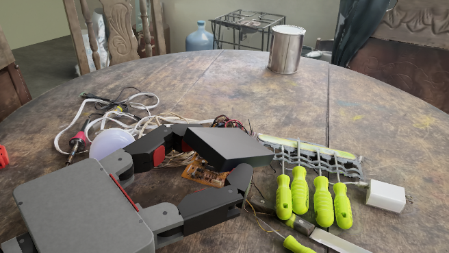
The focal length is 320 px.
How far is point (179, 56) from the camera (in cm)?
114.8
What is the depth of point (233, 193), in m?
0.438
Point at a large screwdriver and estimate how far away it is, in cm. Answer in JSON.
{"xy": [298, 182], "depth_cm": 54.1}
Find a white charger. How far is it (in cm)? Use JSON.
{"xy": [389, 196], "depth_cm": 53.4}
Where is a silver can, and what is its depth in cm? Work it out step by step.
Pixel: (284, 63)
Endpoints: (283, 74), (288, 33)
Size in pixels = sqrt((288 - 283)^2 + (74 - 33)^2) = 41 px
Actual size: about 12.4 cm
Distance = focal length * actual size / size in pixels = 320 * 12.4 / 41 = 96.8 cm
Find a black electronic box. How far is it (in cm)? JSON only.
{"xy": [222, 141], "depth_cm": 51.0}
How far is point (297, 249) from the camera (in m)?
0.448
